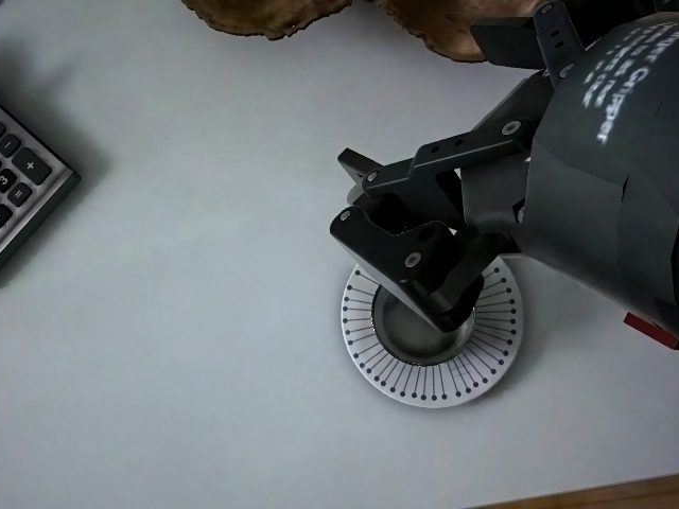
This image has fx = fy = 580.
Could you figure out which of the spot at column 343, row 491 and the spot at column 607, row 60 is farther away?
A: the spot at column 343, row 491 B: the spot at column 607, row 60
A: the spot at column 343, row 491
how far the spot at column 343, row 491 from the spot at column 189, row 241
A: 17 cm B: 8 cm
A: 17 cm
At what distance from the camera does the spot at column 649, row 2 appear?
A: 84 cm B: 41 cm C: 20 cm D: 10 cm
C: 20 cm
Please tell me the depth of the spot at column 407, row 266 as seen from the camera.
A: 4 cm B: 2 cm C: 17 cm D: 8 cm
C: 17 cm
Find out if the spot at column 150, row 48 is farther than 70 cm from the camera
A: No B: Yes
A: No
